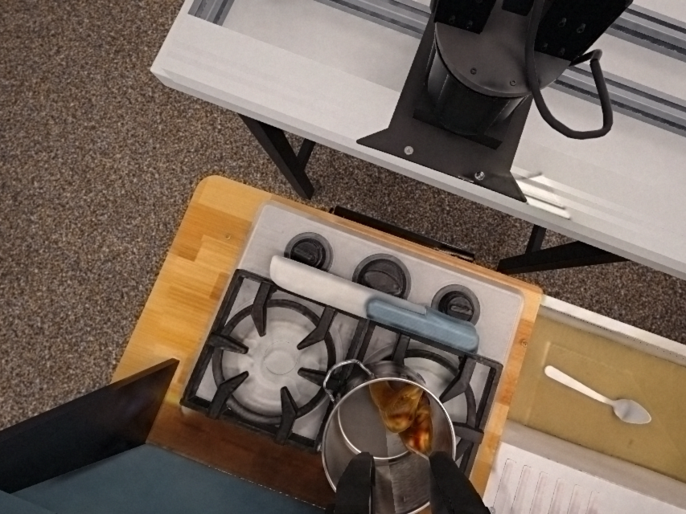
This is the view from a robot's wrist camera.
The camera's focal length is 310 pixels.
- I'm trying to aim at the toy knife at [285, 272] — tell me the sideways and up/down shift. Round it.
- 0.10 metres to the left, 0.12 metres up
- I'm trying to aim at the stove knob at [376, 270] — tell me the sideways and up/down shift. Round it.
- 0.01 metres to the left, 0.12 metres up
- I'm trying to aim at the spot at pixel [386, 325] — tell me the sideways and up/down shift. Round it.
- 0.01 metres to the left, 0.07 metres up
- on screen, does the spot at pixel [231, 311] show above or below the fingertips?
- above
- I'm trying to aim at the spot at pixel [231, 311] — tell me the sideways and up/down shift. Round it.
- 0.16 metres to the left, 0.08 metres up
